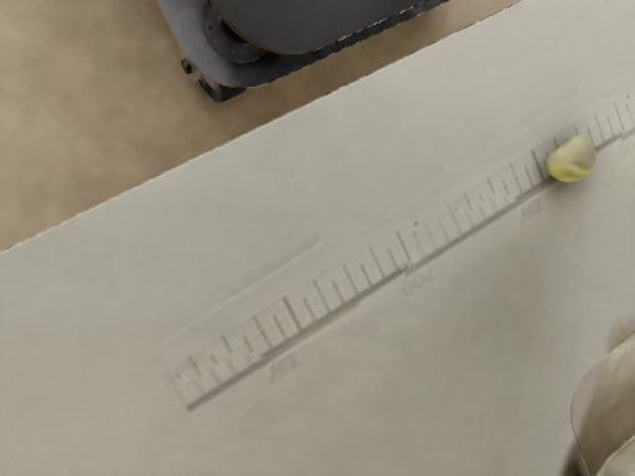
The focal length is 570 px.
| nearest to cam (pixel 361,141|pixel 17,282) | pixel 17,282 |
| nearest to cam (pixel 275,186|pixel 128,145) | pixel 275,186 |
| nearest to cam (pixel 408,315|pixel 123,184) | pixel 408,315 |
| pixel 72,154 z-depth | 820 mm |
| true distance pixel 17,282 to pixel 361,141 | 100 mm |
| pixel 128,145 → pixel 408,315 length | 750 mm |
